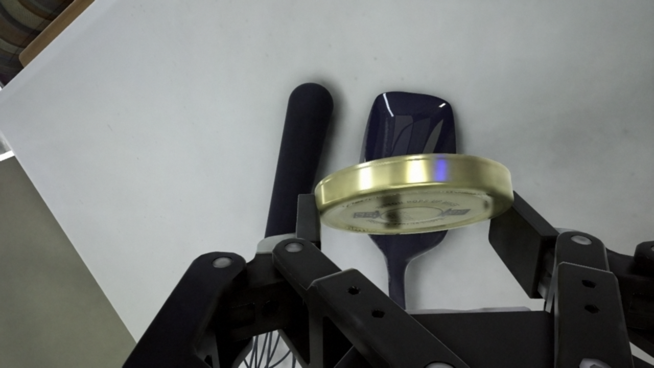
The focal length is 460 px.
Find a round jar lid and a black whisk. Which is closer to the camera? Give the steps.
Round jar lid: at (460, 196), depth ≈ 13.9 cm
Black whisk: at (311, 124), depth ≈ 23.3 cm
Comparison: 13.9 < 23.3
Closer to the camera: round jar lid
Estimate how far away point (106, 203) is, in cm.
42.3
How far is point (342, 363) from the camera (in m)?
0.088
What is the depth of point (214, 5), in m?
0.257
